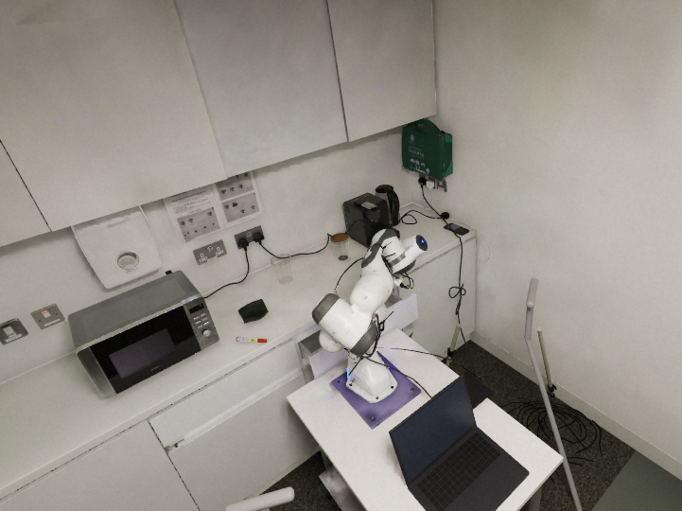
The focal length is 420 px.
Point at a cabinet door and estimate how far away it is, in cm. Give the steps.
Pixel: (270, 45)
Edge pixels: (195, 72), (331, 31)
Size in pixels = √((331 − 195)² + (72 − 31)²) = 142 px
Physical size ≈ 59.3 cm
Distance from the camera = focal length × physical size / size in pixels = 420 × 59.3 / 142 = 175.4 cm
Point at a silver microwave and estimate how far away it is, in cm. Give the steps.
Pixel: (176, 309)
Edge pixels: (124, 292), (160, 371)
Size in pixels = √((160 − 124)² + (371 − 292)²) = 87 px
Physical size ≈ 36.8 cm
Distance from the camera = focal length × physical size / size in pixels = 420 × 36.8 / 87 = 177.7 cm
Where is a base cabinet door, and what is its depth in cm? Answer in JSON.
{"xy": [135, 503], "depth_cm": 162.6}
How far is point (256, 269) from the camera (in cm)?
227.5
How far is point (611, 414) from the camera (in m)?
2.189
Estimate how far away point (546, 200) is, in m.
2.007
